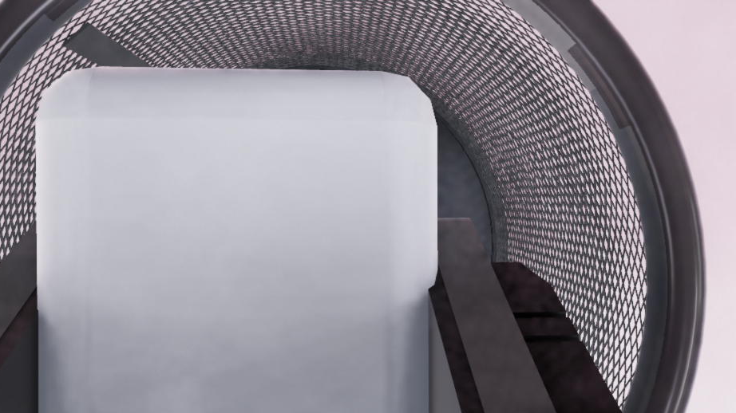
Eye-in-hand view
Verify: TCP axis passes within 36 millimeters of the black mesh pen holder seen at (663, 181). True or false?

false

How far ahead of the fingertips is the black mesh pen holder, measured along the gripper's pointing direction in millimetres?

5 millimeters

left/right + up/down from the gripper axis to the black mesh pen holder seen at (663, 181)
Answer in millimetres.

44 millimeters to the right, 14 millimeters up

